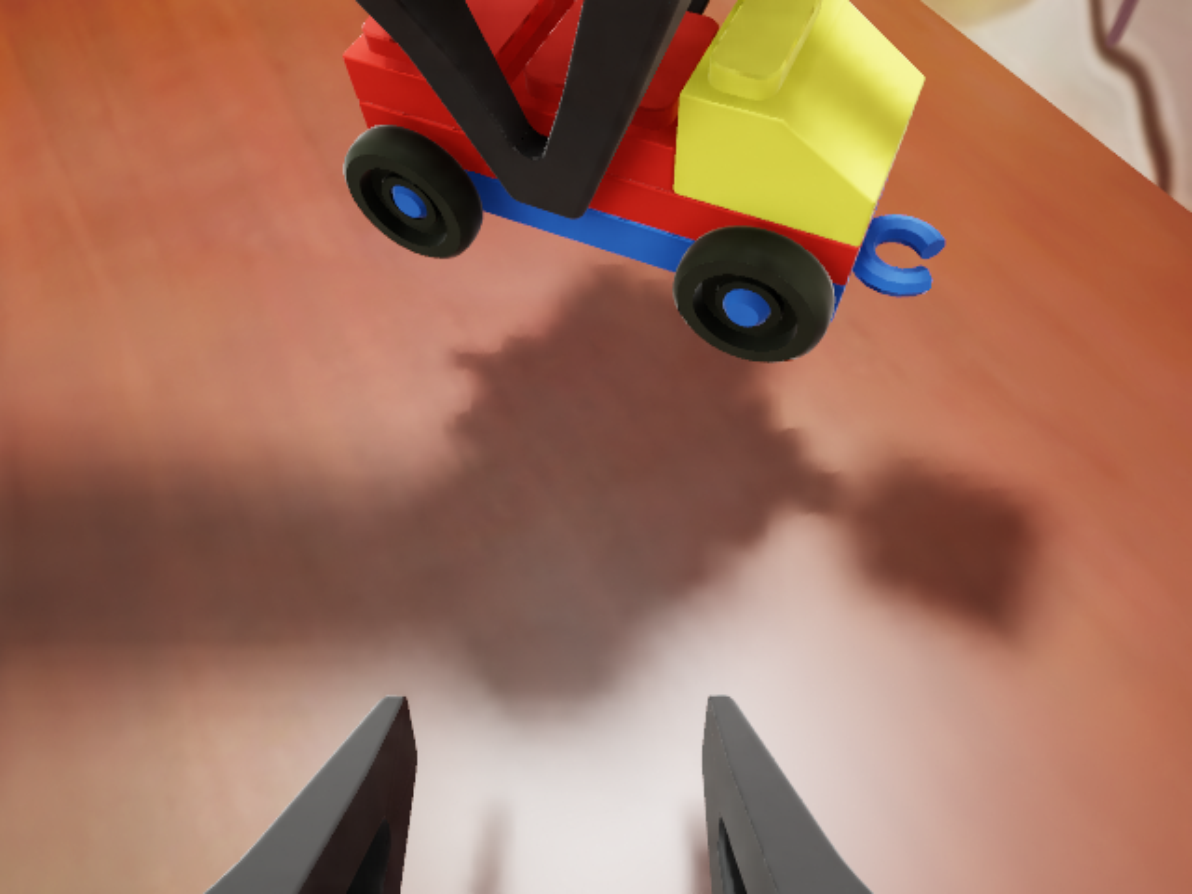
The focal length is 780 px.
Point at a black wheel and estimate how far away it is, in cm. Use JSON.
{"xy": [798, 302], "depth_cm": 12.7}
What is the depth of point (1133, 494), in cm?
21.6
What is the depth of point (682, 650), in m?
0.200
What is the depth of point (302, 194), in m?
0.284
